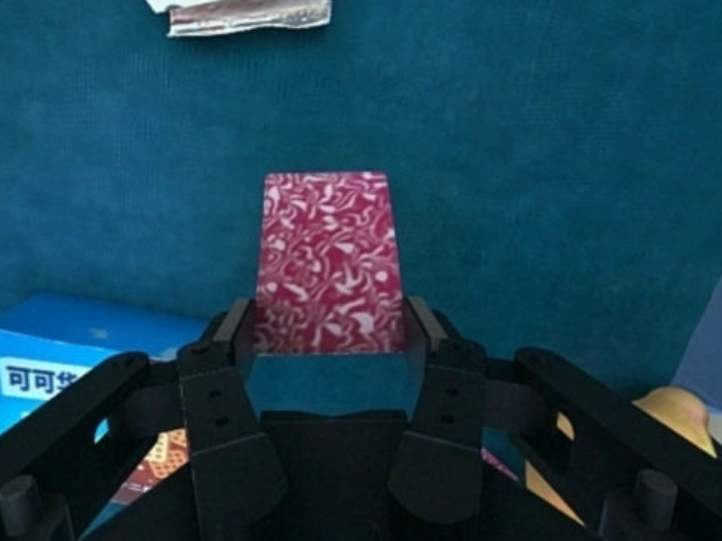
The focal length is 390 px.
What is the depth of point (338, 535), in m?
0.056
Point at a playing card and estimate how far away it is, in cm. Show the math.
Pixel: (349, 237)
Endpoints: (259, 264), (397, 262)
Span in pixels = √((397 - 259)² + (264 - 262)²) = 138 px
Physical span ≈ 5.7 cm
Distance = focal length × physical span / span in pixels = 390 × 5.7 / 138 = 16.1 cm
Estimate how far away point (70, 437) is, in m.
0.077
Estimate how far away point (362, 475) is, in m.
0.067
